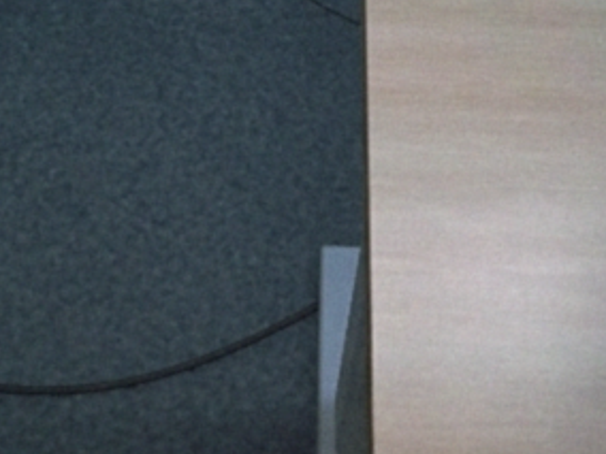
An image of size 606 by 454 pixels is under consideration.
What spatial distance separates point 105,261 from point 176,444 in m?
0.20

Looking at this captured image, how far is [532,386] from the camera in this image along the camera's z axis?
0.619 ft

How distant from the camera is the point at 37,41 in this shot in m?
1.04

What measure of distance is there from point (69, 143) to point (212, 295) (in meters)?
0.24

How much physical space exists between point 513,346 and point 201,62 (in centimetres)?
88.0

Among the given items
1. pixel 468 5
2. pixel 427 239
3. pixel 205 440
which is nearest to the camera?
pixel 427 239

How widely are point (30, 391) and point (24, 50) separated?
1.381ft

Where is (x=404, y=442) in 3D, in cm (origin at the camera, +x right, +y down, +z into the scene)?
(2.0, 4.3, 18.2)

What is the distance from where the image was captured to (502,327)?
0.20 m

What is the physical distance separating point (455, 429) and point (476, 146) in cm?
7.1

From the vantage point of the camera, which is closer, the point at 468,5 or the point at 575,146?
the point at 575,146

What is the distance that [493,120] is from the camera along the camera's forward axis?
0.22 meters

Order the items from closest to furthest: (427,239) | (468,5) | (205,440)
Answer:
1. (427,239)
2. (468,5)
3. (205,440)

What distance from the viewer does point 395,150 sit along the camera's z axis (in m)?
0.22

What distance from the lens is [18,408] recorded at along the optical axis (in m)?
0.82

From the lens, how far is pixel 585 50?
0.23 meters

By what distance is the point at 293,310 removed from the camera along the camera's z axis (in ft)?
2.89

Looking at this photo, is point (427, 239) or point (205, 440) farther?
point (205, 440)

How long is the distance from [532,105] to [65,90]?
0.85 m

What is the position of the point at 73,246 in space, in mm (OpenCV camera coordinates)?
(-233, 19, 908)

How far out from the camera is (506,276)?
0.661 feet

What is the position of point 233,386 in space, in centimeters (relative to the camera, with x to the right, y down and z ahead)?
(-6.5, 14.9, 83.9)
